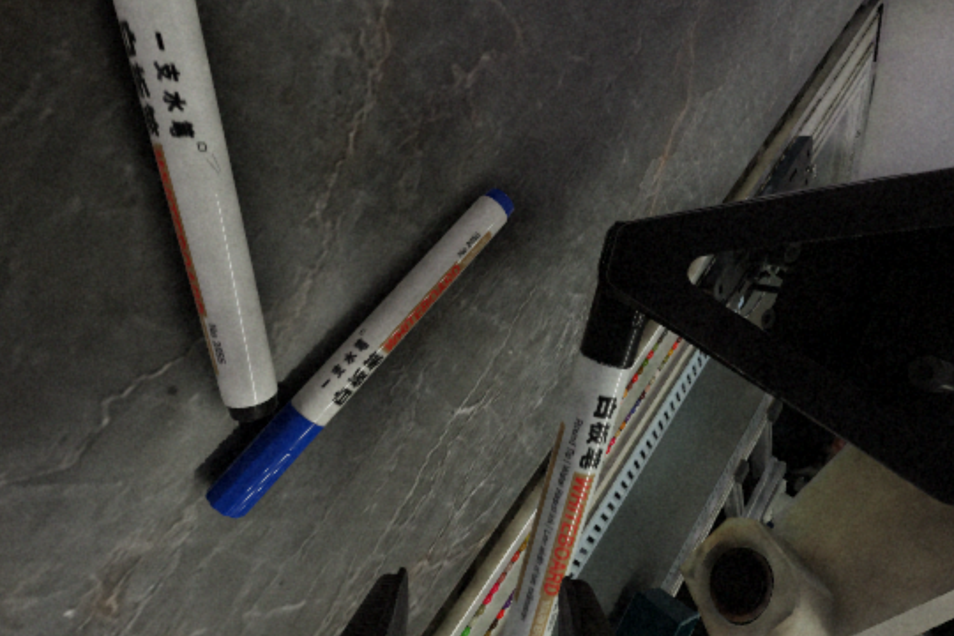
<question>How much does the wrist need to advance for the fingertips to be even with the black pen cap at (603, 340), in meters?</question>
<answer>0.029m forward.</answer>
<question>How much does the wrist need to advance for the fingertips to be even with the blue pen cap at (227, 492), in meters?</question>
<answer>0.032m forward.</answer>
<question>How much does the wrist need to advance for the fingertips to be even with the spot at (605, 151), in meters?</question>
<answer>0.156m forward.</answer>
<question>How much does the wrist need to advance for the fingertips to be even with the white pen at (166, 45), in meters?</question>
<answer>0.032m forward.</answer>
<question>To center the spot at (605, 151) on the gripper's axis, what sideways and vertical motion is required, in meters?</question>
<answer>Move the gripper 0.056m right and 0.099m up.</answer>
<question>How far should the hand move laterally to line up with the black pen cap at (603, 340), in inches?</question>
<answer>Something like 1.1in right.</answer>
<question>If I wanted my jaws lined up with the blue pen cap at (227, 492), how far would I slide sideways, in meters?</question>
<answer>Probably 0.076m left.</answer>
